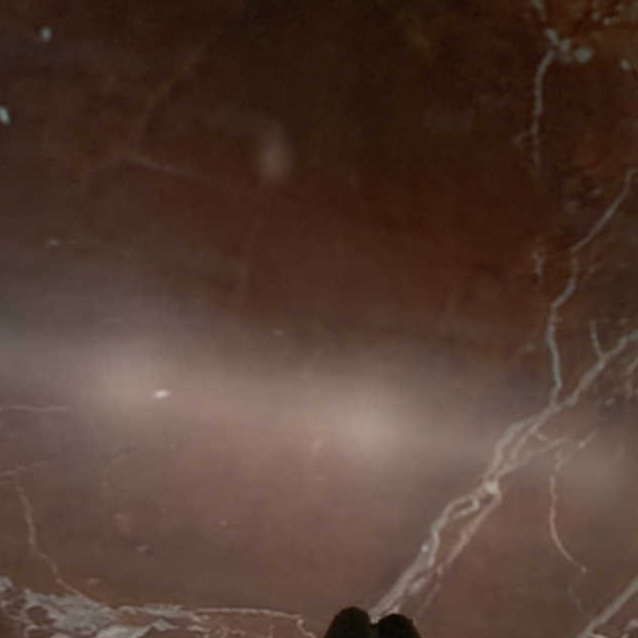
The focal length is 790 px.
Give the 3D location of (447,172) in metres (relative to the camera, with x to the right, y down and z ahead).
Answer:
(0.022, -0.025, 0.135)

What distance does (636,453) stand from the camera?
15.4 centimetres

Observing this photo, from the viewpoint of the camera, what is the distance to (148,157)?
13.4 cm

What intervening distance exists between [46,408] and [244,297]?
1.72 inches

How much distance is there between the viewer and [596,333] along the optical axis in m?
0.145

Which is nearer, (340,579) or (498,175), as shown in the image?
(498,175)

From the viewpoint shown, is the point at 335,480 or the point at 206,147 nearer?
the point at 206,147

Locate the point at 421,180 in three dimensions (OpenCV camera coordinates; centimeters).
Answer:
(1.8, -2.4, 13.5)

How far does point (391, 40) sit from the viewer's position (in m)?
0.128

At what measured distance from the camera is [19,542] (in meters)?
0.159

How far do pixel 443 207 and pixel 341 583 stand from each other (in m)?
0.081

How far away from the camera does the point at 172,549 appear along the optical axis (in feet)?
0.525

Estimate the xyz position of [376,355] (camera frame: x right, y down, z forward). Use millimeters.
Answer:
(11, 7, 146)

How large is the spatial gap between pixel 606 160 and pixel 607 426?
52mm

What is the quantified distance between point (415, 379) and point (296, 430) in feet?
0.082

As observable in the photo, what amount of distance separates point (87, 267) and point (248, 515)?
0.190 ft

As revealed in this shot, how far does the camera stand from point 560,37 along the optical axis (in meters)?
0.128

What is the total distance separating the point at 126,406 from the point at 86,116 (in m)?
0.053

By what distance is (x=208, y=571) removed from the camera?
0.531 feet

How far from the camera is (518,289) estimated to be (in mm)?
142
